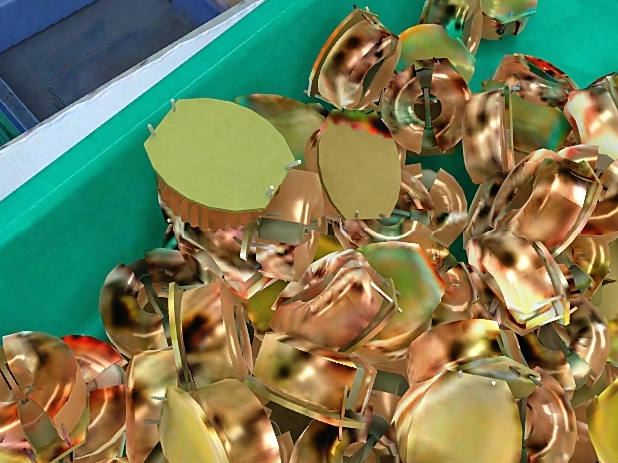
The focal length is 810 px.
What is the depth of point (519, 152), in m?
0.269
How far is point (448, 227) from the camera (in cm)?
26.1
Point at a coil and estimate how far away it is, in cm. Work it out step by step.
Position in the image: (234, 166)
Edge pixels: (158, 124), (268, 201)
Size in the image = √((268 - 158)² + (201 - 124)²) = 134 px
Physical size ≈ 3.3 cm
Distance = focal length · physical size / size in the image = 810 · 3.3 / 134 = 19.9 cm
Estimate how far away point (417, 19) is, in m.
0.318
